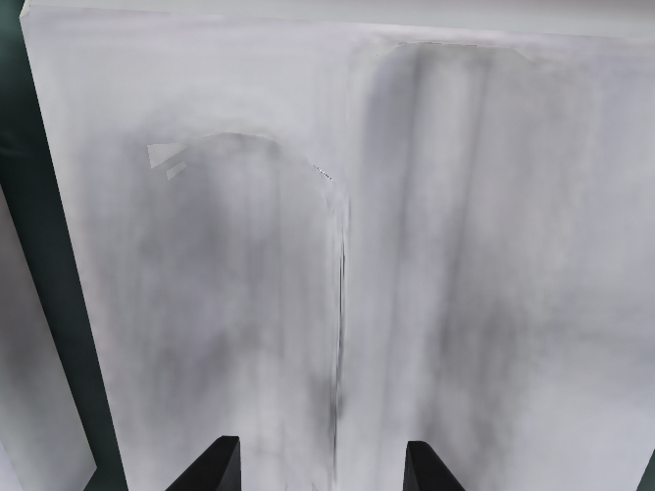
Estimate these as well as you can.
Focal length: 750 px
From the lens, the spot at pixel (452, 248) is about 0.128 m away.
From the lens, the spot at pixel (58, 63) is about 0.089 m away.
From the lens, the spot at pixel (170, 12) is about 0.086 m away.
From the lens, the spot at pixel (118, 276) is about 0.109 m away.
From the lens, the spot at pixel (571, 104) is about 0.092 m away.
